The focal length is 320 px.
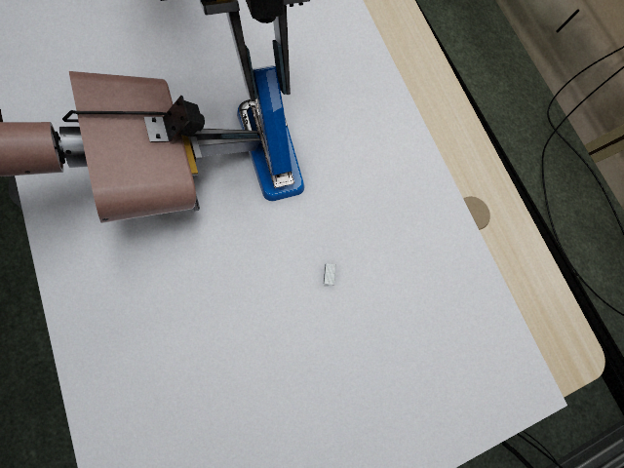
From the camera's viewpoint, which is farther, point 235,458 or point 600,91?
point 600,91

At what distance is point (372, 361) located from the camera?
1.175ft

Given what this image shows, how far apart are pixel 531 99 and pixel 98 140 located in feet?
5.160

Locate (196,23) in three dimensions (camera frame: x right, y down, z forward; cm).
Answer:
(-15.7, -28.6, 43.4)

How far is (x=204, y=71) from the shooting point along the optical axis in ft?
1.371

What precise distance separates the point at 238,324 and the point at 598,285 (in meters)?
1.371

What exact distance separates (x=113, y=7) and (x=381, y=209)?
444mm

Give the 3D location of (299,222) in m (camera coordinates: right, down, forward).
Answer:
(-0.015, -0.014, 0.386)

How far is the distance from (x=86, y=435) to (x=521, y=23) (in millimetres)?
1869

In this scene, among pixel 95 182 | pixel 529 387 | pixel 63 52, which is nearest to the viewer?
pixel 95 182

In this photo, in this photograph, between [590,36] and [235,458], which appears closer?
[235,458]

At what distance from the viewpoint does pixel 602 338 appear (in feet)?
3.400

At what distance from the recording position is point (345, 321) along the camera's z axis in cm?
36.5

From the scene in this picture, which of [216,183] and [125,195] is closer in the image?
[125,195]

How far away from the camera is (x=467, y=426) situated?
1.162ft

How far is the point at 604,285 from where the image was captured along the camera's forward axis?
115.1cm

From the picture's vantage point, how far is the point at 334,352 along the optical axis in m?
0.355

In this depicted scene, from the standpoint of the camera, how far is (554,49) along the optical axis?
4.169 feet

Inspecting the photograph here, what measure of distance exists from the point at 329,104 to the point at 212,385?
369mm

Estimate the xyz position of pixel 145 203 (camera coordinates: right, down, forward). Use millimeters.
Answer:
(-150, -28, 288)

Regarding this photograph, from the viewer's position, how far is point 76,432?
30.8cm

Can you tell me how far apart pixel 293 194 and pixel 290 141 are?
6.7 centimetres

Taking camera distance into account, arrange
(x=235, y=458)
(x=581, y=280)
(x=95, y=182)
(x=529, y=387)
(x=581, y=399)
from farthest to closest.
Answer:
(x=581, y=280) → (x=581, y=399) → (x=529, y=387) → (x=235, y=458) → (x=95, y=182)
